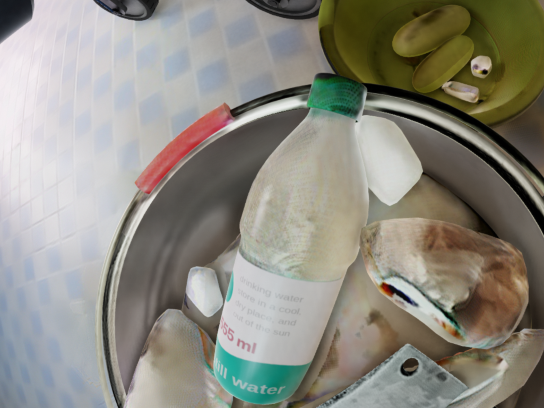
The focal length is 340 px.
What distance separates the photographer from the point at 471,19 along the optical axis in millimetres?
410

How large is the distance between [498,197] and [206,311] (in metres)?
0.21

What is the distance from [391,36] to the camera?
46.9 centimetres

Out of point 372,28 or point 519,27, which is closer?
point 519,27

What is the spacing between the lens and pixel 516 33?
1.105ft

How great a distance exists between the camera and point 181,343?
0.741 feet

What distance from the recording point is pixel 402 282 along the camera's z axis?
0.14 meters

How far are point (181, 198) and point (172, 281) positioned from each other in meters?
0.08

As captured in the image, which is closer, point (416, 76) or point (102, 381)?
point (102, 381)

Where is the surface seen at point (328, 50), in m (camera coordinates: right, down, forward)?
(0.070, -0.188, 0.383)

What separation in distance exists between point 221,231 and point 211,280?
0.08 metres

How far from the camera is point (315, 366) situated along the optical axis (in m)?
0.20

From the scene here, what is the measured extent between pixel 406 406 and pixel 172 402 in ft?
0.52

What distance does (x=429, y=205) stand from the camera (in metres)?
0.22

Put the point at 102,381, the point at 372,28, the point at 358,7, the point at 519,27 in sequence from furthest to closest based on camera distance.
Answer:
the point at 372,28 > the point at 358,7 > the point at 519,27 > the point at 102,381

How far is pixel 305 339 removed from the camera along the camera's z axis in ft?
0.57

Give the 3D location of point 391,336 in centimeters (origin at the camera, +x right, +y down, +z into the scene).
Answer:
(7.3, 8.1, 18.7)
